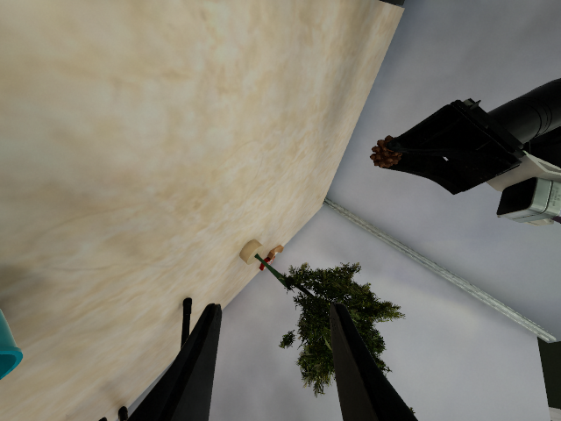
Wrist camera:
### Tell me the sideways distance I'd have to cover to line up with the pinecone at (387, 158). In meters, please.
0.156m right

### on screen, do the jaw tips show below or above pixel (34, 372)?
above

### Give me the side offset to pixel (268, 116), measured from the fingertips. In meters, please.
0.015m left

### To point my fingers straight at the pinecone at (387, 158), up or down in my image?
up

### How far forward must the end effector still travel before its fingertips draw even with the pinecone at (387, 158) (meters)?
about 0.192m

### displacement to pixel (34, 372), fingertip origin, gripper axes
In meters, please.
0.270m left, 0.145m down, 0.042m forward

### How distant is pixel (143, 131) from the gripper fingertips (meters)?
about 0.178m

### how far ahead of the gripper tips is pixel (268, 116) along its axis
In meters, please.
about 0.216m

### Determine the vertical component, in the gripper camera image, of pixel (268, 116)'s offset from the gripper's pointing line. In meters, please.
0.125m up

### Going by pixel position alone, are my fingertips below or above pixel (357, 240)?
below

